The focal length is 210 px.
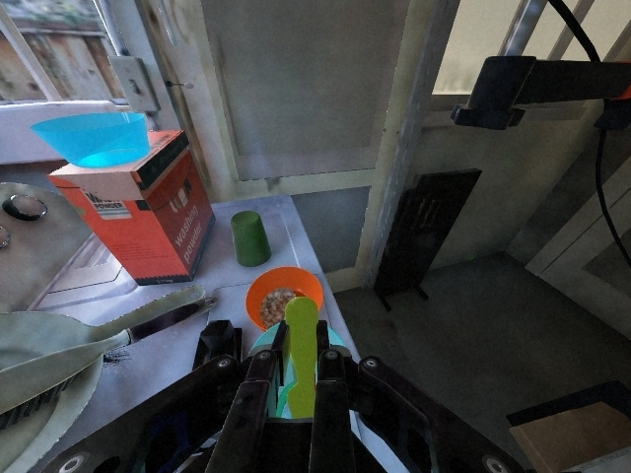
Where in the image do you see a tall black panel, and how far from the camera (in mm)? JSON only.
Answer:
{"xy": [447, 199], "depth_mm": 1028}

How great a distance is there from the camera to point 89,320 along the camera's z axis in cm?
34.4

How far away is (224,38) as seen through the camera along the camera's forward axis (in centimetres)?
56.1

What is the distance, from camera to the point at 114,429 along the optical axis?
0.218ft

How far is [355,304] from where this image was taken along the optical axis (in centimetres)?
140.2

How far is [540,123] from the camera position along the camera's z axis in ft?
3.489

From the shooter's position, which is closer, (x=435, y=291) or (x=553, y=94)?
(x=553, y=94)

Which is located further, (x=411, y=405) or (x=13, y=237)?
(x=13, y=237)

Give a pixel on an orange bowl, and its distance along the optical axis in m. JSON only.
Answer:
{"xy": [263, 288], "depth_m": 0.363}

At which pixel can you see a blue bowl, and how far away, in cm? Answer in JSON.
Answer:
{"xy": [85, 148], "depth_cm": 25.2}

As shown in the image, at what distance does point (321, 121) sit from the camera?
0.759 m

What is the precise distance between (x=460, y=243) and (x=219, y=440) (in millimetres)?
1854

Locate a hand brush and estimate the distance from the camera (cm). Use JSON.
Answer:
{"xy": [24, 385], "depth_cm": 20.4}

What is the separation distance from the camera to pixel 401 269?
4.277 ft

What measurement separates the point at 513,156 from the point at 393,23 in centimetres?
100.7

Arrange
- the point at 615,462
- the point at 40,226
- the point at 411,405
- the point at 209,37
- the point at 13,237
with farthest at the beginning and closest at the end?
the point at 209,37 → the point at 40,226 → the point at 13,237 → the point at 615,462 → the point at 411,405

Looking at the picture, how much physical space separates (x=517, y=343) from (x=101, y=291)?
1.861 meters

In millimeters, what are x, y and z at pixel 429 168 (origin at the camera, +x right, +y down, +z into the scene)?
(561, -338, 1023)

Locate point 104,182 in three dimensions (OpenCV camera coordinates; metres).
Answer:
(-0.279, -0.071, 0.274)

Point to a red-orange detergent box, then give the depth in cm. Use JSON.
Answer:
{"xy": [174, 225], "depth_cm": 36.1}

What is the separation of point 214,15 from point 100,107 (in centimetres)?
36.7

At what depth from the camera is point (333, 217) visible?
1061 millimetres
